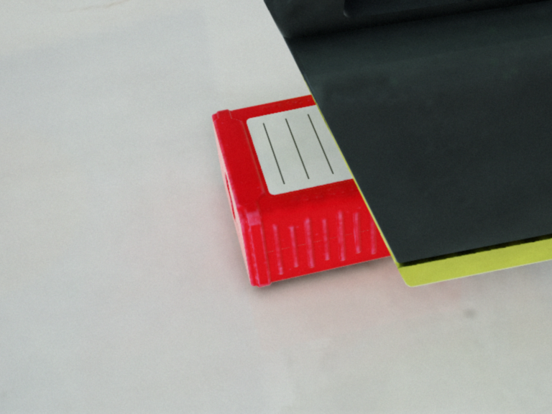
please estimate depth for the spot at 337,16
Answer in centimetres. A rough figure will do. About 10 centimeters.
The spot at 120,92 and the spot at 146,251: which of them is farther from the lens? The spot at 120,92, I'd say.
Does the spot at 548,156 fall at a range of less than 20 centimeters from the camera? yes
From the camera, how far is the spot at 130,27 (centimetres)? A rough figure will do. Around 26 centimeters.
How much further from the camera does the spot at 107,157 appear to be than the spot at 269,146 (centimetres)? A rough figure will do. Something like 4 centimeters.
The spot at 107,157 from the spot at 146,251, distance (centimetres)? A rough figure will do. I get 4 centimeters.
